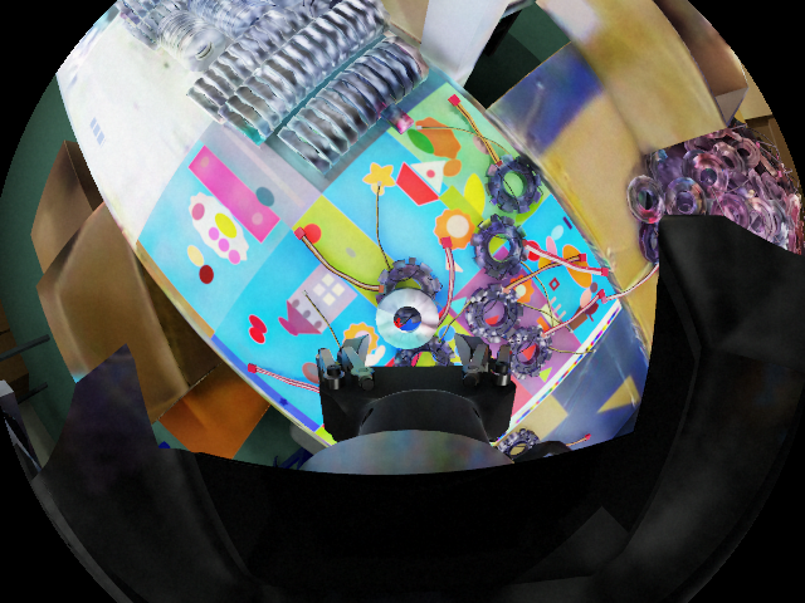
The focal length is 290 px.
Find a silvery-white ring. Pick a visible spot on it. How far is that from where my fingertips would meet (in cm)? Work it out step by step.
Where the fingertips would meet: pixel (411, 336), depth ~ 24.1 cm
Silvery-white ring: pixel (399, 294), depth ~ 26.3 cm
Ahead = object depth - fingertip depth = 26.3 - 24.1 = 2.2 cm
Right of the fingertips ~ -1.1 cm
Down from the fingertips ~ -3.6 cm
Straight-line distance = sqrt(ahead**2 + right**2 + down**2) = sqrt(2.2**2 + (-1.1)**2 + (-3.6)**2) = 4.4 cm
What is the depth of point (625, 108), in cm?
22.2
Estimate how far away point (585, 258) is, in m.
0.285
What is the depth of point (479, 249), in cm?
27.6
